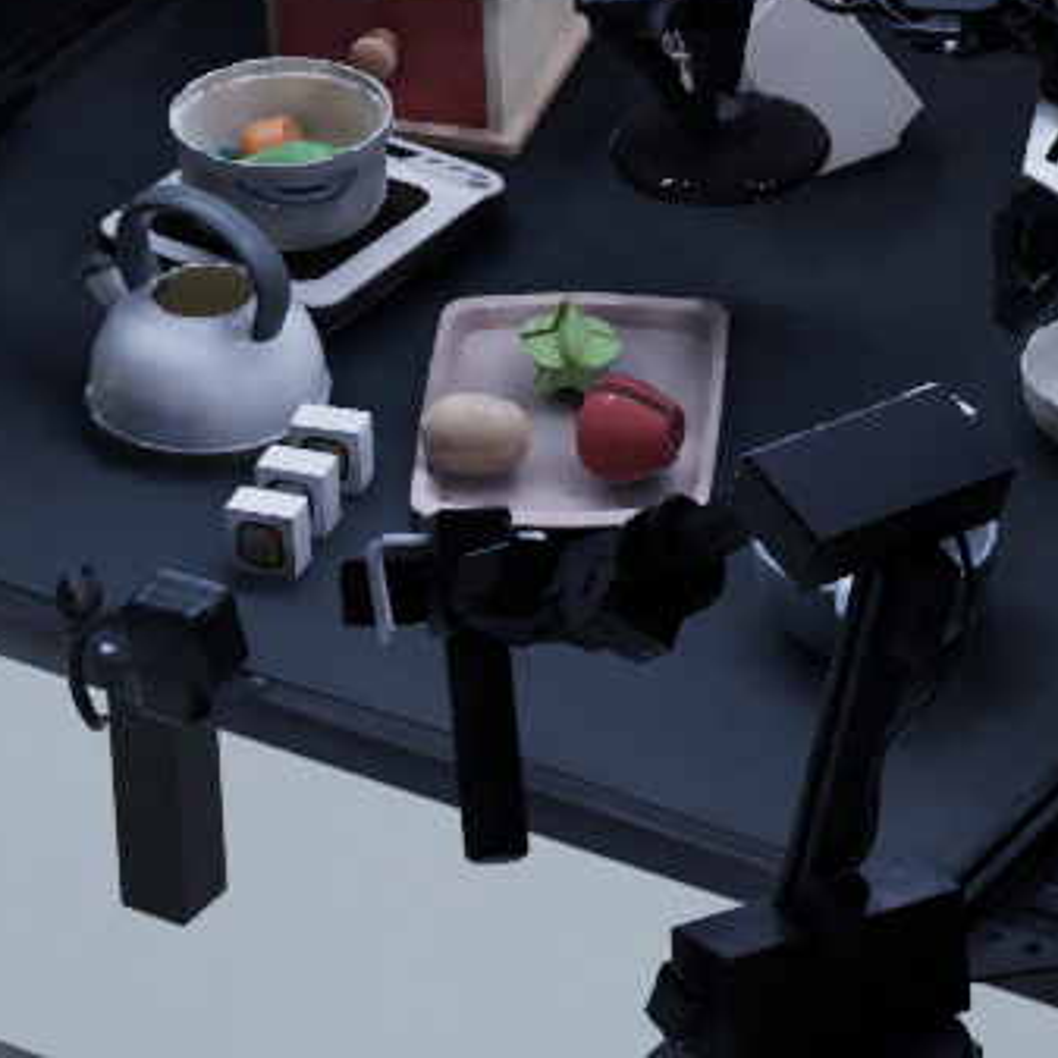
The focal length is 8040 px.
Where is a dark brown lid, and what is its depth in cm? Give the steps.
Location: (679, 164)
Edges: (609, 163), (831, 136)
Apparent span = sqrt((831 - 609)**2 + (163 - 136)**2) = 224 px
Actual span ~ 11.4 cm
Depth = focal length * actual span / apparent span = 8040 * 11.4 / 224 = 409.2 cm
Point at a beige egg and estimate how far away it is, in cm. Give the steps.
Location: (488, 444)
Edges: (420, 433), (530, 433)
Apparent span = 530 - 420 = 110 px
Actual span ~ 5.5 cm
Depth = focal length * actual span / apparent span = 8040 * 5.5 / 110 = 402.0 cm
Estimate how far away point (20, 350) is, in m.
4.148
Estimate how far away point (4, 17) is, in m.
4.462
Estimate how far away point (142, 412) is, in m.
4.034
